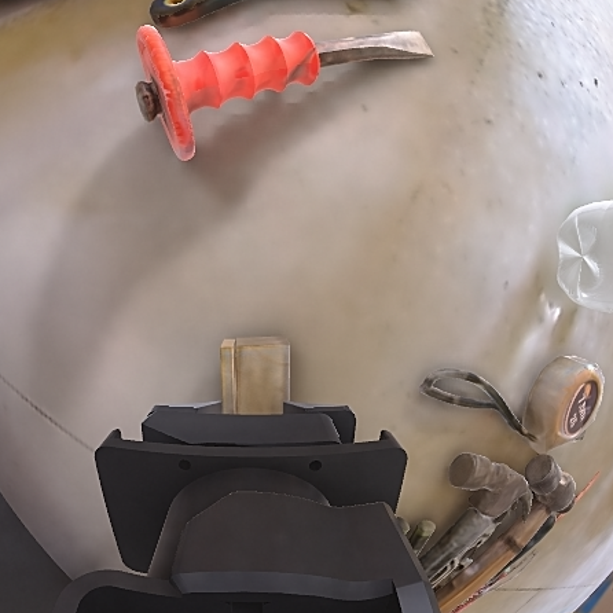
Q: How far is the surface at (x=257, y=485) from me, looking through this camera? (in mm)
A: The camera is 88 mm from the surface at (x=257, y=485).
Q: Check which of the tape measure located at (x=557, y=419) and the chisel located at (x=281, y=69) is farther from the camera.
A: The tape measure is further.
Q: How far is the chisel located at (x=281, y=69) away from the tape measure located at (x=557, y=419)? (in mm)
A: My estimate is 306 mm.
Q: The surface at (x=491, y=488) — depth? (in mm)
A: It's about 231 mm away.
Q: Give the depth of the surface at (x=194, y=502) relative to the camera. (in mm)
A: About 82 mm from the camera.
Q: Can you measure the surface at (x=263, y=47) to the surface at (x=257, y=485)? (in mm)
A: The distance is about 194 mm.
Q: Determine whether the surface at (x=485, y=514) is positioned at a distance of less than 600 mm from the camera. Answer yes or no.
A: yes
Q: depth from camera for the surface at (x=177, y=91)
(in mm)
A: Looks like 113 mm.
